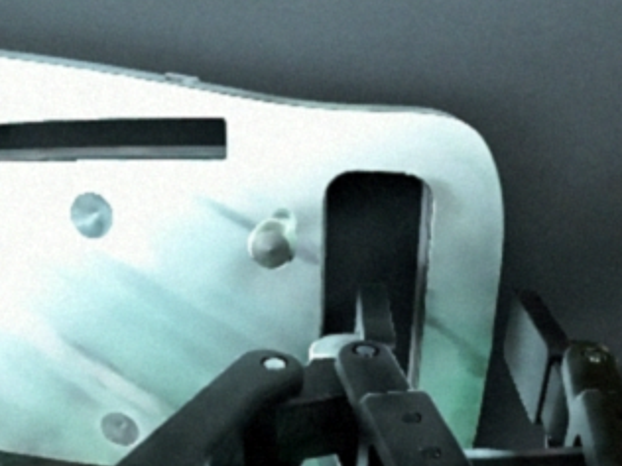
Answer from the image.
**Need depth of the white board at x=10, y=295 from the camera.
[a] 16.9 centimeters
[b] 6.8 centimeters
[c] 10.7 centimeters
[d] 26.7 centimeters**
a

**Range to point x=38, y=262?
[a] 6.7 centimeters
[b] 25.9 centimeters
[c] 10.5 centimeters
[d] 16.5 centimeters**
d

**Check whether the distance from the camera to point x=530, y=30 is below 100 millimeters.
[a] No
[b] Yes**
a

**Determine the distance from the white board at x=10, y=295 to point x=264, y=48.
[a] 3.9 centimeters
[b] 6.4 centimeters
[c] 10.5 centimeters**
c

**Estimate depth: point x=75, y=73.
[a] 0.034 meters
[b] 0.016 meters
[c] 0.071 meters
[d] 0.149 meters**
d

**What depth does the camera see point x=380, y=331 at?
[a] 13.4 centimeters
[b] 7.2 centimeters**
a

